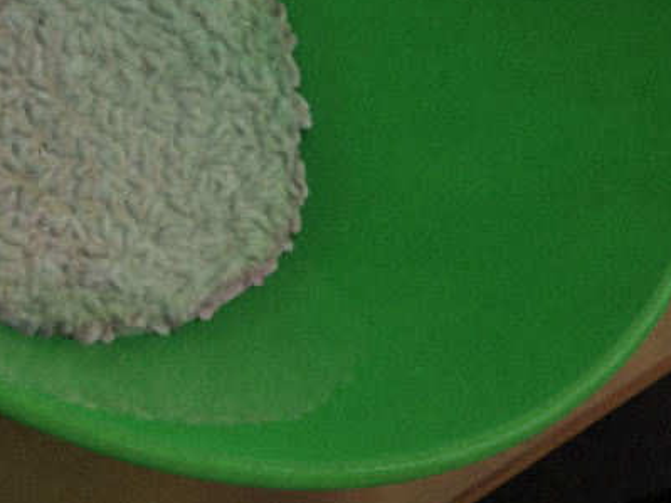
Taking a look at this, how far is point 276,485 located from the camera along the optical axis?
0.480ft

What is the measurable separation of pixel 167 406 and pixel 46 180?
0.04 metres

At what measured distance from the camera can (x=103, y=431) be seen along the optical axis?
0.14 meters

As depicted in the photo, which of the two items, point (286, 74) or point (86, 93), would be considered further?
point (286, 74)

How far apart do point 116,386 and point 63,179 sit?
3.7 cm

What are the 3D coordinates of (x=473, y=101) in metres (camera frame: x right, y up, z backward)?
(0.022, 0.024, -0.232)

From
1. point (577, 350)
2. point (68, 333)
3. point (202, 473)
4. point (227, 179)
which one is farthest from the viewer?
point (227, 179)

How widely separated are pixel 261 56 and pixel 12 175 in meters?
0.05

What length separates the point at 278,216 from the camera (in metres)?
0.23

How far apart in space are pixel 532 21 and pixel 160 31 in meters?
0.06

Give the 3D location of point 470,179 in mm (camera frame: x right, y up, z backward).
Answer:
(21, 11, -225)

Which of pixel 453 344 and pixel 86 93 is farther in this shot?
pixel 86 93

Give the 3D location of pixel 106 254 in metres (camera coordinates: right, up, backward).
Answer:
(-0.033, 0.000, -0.210)

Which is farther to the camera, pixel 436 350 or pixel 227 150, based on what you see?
pixel 227 150

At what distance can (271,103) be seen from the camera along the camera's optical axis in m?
0.24

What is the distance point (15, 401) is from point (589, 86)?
0.12m

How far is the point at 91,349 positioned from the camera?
20.2cm

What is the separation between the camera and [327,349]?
20.4 centimetres

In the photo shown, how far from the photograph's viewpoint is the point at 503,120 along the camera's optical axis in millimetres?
228

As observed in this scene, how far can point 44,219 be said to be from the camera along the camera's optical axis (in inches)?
8.11

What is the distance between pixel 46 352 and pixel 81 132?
0.04m

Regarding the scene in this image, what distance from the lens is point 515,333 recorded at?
0.19 meters

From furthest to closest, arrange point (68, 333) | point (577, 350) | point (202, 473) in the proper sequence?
point (68, 333) → point (577, 350) → point (202, 473)
